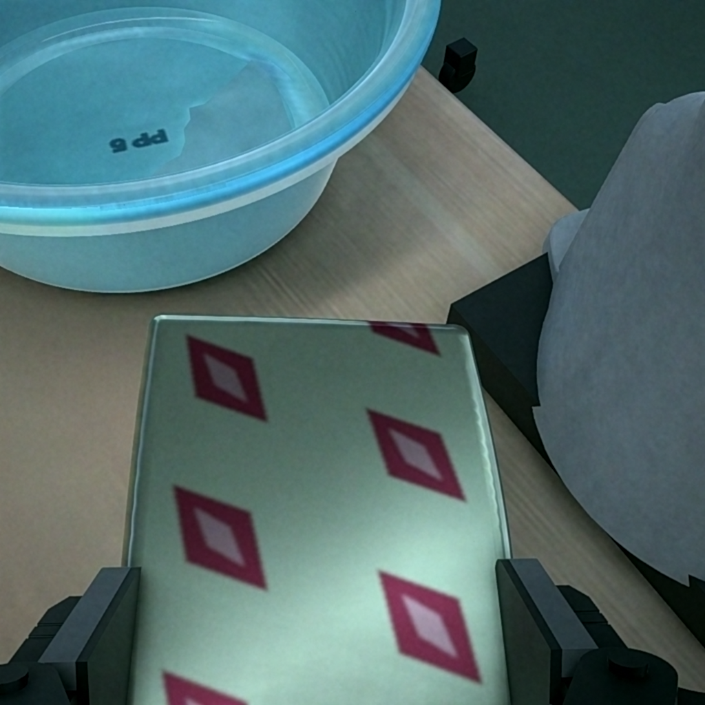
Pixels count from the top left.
Can you see whether the spot at [225, 514] or the spot at [498, 366] is farther from the camera?
spot at [498, 366]
The spot at [84, 100]: how much farther than the spot at [448, 487] in mm? Number only.
226
Checking: how far is the spot at [299, 610] from the spot at [84, 100] in mm? Number only.
310
Find the distance between the spot at [299, 610] and the camera. (in mm) Number only.
144
How far away does the spot at [179, 460] sit from the point where this was shot in mm? Number only.
157
I want to know how far the spot at [508, 178] is from the camera. (in mm) Number only.
377
how far is the spot at [508, 178] from the spot at [225, 514] in real life
(in mm) Number only.
266
